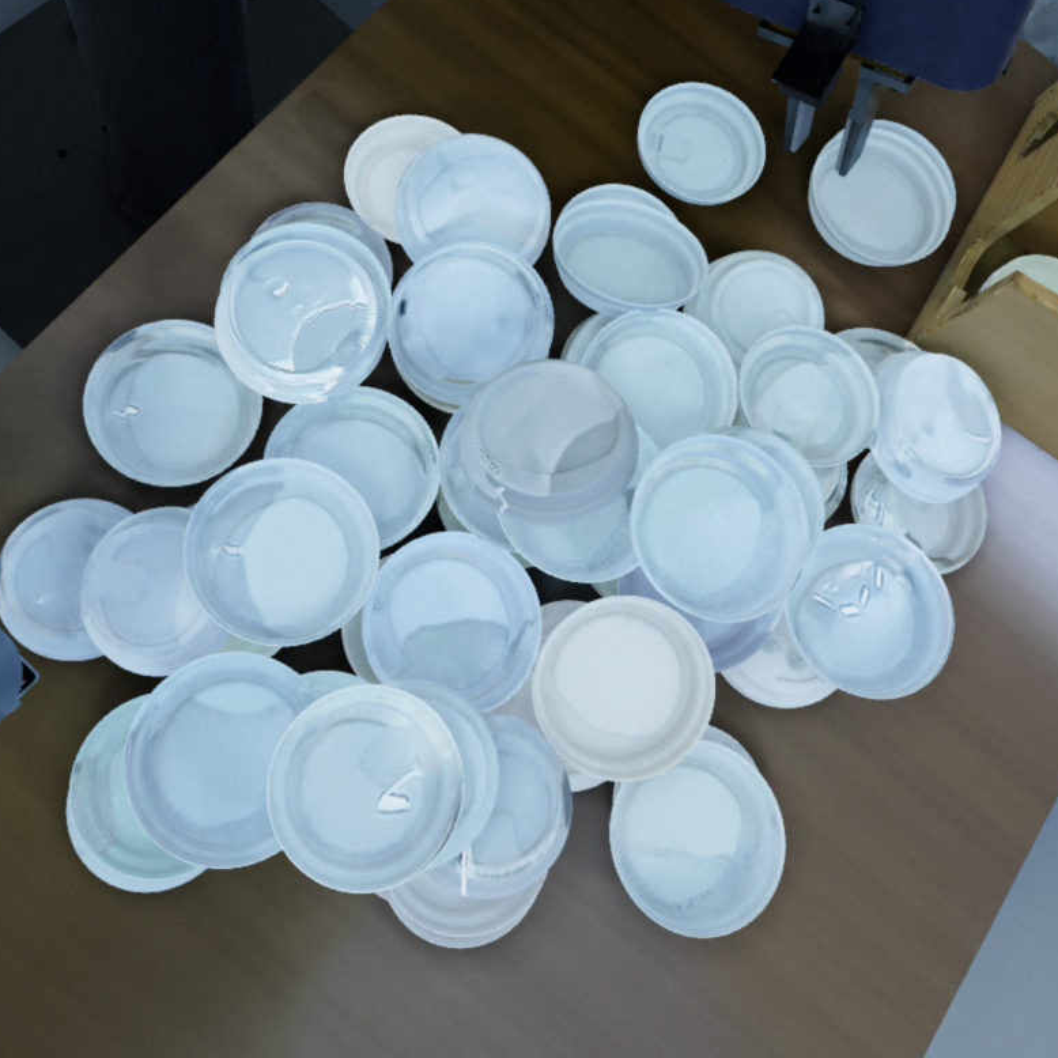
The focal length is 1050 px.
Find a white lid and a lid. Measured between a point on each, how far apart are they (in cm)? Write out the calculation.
White lid: pixel (892, 196), depth ≈ 65.0 cm
Lid: pixel (626, 669), depth ≈ 52.8 cm
Offset across the image ≈ 31.8 cm
Depth offset = 65.0 − 52.8 = 12.2 cm
Straight-line distance = √(offset across the image² + depth offset²) = √(31.8² + 12.2²) = 34.1 cm
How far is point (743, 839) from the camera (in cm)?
53.7
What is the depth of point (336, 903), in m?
0.513
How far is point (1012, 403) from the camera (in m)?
0.623
